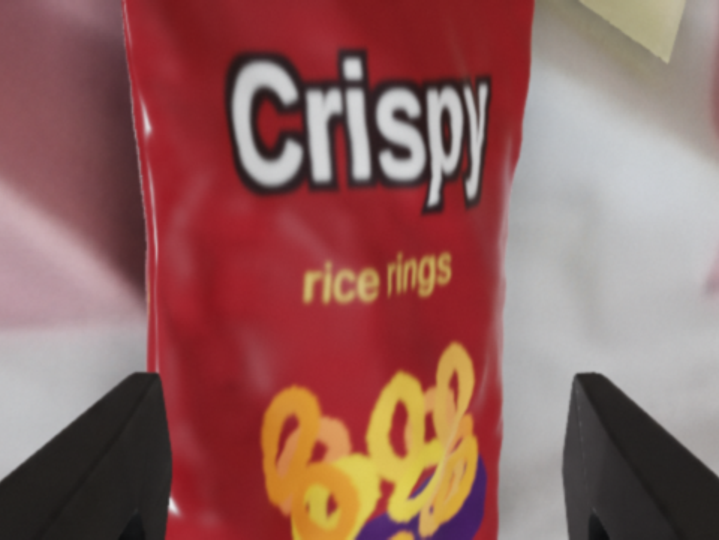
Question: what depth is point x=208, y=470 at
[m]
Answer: 0.226 m from the camera.

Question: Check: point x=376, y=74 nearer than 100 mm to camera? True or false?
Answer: false

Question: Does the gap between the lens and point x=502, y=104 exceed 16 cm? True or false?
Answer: true

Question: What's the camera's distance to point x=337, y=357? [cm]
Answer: Its depth is about 23.5 cm.

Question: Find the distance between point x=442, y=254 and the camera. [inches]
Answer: Roughly 9.7 in.

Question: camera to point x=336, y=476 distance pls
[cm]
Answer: Roughly 24.9 cm.

